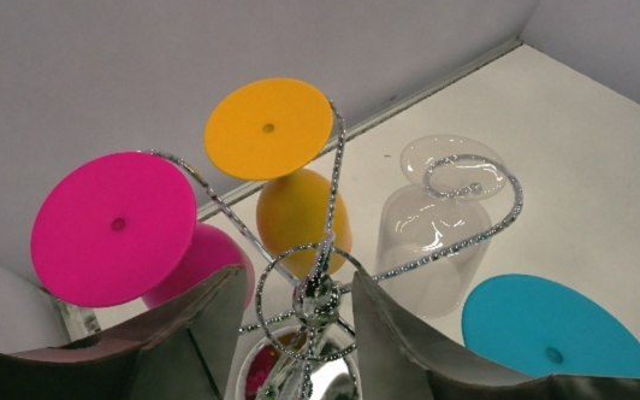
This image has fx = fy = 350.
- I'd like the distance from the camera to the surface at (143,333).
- About 3 in
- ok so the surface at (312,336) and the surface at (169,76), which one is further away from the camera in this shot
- The surface at (169,76)
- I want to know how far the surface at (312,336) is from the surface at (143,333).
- About 4 in
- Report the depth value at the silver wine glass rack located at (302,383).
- About 6 in
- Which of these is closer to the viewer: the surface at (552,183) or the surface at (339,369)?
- The surface at (339,369)
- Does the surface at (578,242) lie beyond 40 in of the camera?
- No
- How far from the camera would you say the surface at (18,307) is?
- About 16 in
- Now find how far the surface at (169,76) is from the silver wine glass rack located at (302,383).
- About 14 in
